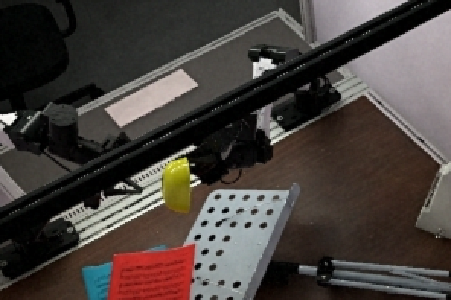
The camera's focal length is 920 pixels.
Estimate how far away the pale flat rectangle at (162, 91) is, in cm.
270.8
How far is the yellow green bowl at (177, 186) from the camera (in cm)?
189.4
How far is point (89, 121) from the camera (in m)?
2.63
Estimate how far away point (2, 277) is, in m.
2.26
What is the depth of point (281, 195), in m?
2.28
